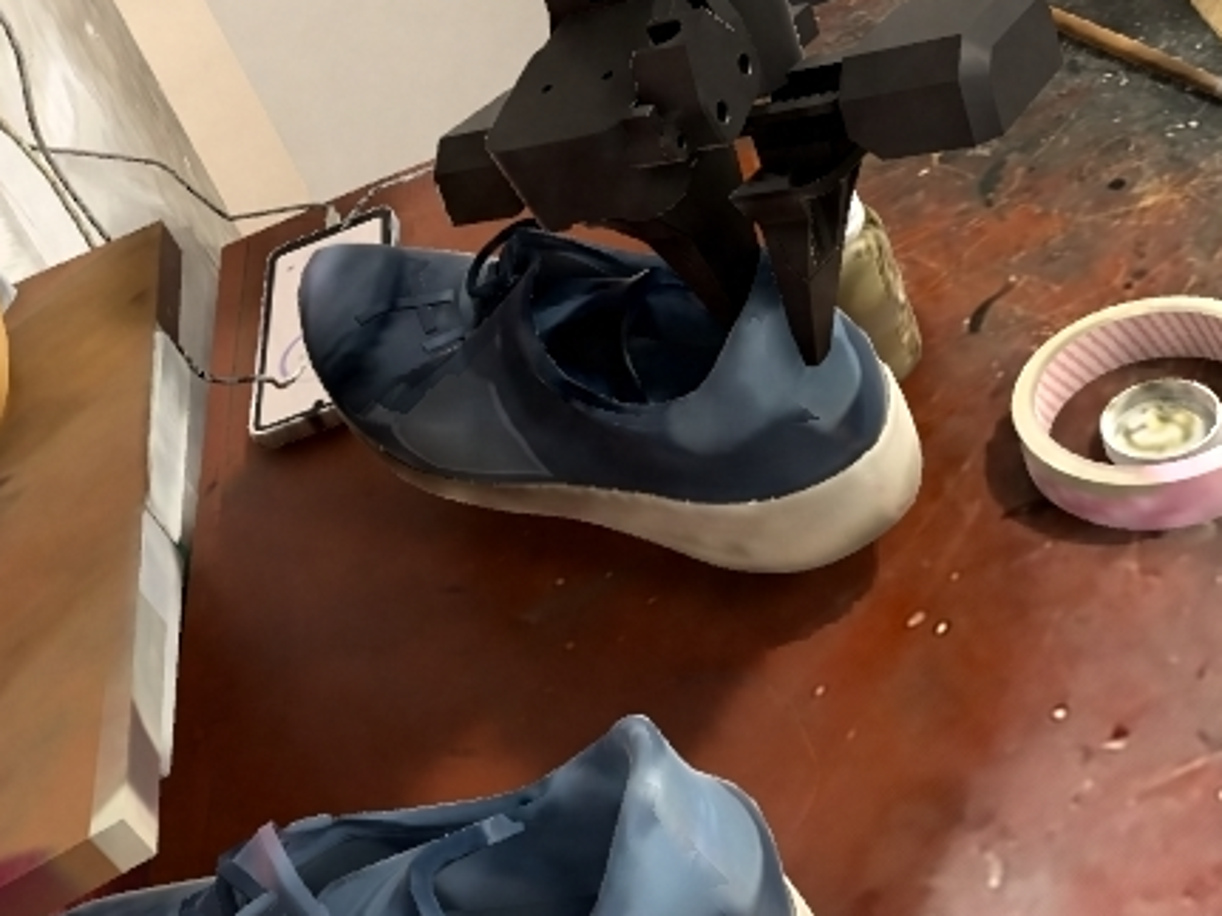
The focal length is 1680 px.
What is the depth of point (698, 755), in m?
0.587
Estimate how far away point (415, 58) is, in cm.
215.8
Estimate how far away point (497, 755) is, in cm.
62.7
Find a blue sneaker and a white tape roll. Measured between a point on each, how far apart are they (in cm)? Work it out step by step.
Blue sneaker: pixel (608, 423), depth ≈ 57.6 cm
White tape roll: pixel (1067, 475), depth ≈ 57.4 cm
Gap across the image ≈ 15.7 cm
Depth gap = 57.6 - 57.4 = 0.2 cm
Straight-line distance = √(gap across the image² + depth gap²) = √(15.7² + 0.2²) = 15.7 cm
